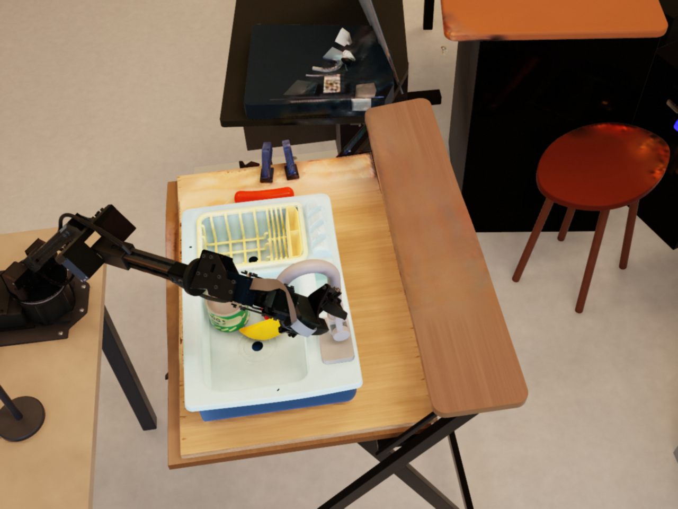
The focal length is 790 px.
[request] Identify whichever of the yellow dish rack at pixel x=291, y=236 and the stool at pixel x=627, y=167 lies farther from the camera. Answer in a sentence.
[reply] Given the yellow dish rack at pixel x=291, y=236 and the stool at pixel x=627, y=167, the farther one from the lens is the stool.
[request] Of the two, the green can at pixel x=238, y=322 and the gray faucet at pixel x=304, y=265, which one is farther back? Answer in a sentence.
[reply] Comparing how far the green can at pixel x=238, y=322 and the gray faucet at pixel x=304, y=265 are from the camera, the farther is the green can.
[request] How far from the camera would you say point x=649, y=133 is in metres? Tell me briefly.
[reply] The camera's distance to point x=649, y=133 comes out to 2.01 metres.
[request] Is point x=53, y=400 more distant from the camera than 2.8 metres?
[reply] No
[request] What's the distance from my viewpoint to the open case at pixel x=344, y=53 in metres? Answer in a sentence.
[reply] The open case at pixel x=344, y=53 sits 1.81 metres from the camera.
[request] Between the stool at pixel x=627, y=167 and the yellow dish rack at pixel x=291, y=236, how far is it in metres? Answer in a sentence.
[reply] Measured in 3D, the distance from the yellow dish rack at pixel x=291, y=236 to the stool at pixel x=627, y=167 is 1.00 metres.
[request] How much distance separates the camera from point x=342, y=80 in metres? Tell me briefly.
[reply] The depth at point x=342, y=80 is 1.79 metres.
